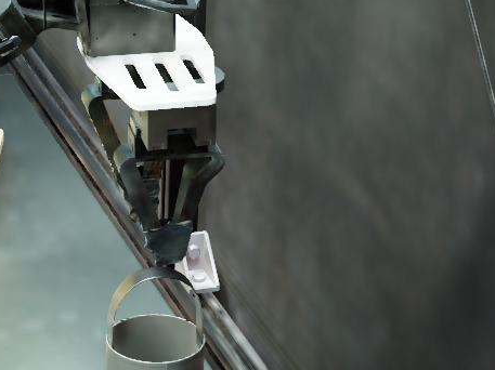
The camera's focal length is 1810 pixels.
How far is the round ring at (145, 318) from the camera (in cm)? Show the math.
Actual size ≈ 5.4 cm
Endpoints: (107, 318), (202, 318)
Size in pixels = 202 - 107 = 95 px
Depth = focal length * actual size / size in pixels = 1810 * 5.4 / 95 = 102.9 cm
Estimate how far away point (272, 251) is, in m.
1.01
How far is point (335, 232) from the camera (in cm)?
92.3
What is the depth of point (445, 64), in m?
0.79
